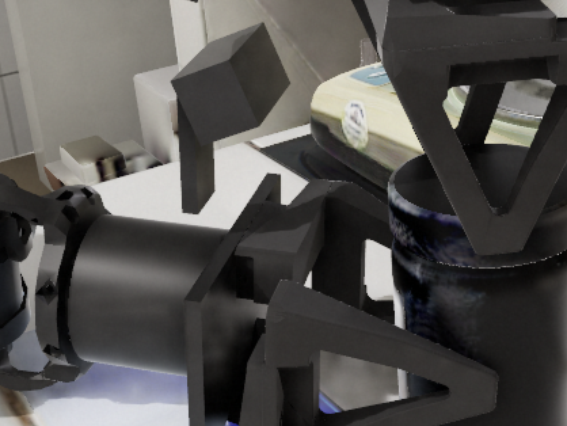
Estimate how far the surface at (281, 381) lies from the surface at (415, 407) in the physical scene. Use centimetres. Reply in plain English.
~4.5 centimetres

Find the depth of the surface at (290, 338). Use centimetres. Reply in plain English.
35.4 centimetres.

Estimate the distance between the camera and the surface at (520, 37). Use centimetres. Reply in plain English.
It's about 29.5 centimetres away.

